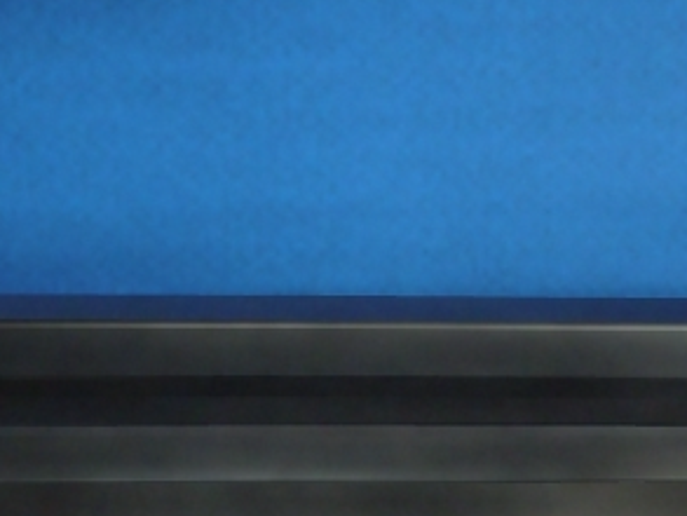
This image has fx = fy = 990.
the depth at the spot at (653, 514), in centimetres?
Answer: 13.6 centimetres
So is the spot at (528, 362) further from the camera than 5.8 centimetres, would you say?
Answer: Yes
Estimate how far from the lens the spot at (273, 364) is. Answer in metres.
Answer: 0.104 metres
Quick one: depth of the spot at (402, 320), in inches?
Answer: 4.0 inches
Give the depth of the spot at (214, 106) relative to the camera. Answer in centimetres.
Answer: 10.7 centimetres
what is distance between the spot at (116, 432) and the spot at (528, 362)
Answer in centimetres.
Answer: 4.5 centimetres
